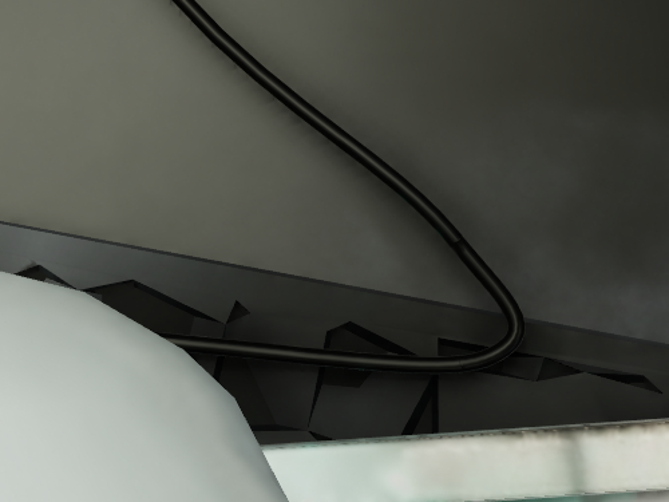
Does the point at [424, 184] sit beyond the 40 cm mark from the camera? (yes/no)
Yes.
Tell me how far into the scene the point at [446, 155] sits, measured from the camera.
It's roughly 97.7 cm from the lens.
how far is it the point at [424, 184] to the point at [133, 336]
Around 41.7 cm, point to point.
